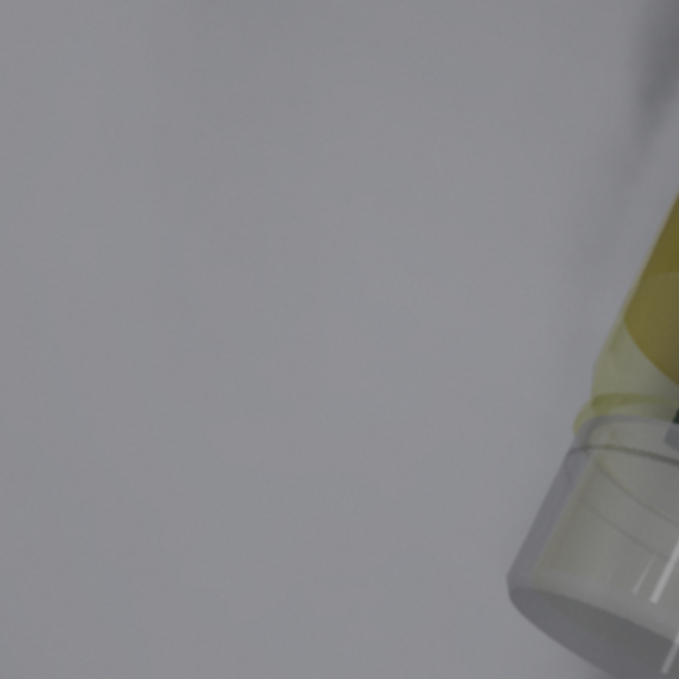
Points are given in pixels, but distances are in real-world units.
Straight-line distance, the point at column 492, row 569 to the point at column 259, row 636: three centimetres.
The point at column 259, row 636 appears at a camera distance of nineteen centimetres.
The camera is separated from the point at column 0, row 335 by twenty-one centimetres.
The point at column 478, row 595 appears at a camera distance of nineteen centimetres.
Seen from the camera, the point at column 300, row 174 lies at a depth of twenty-two centimetres.
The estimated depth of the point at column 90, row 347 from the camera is twenty-one centimetres.
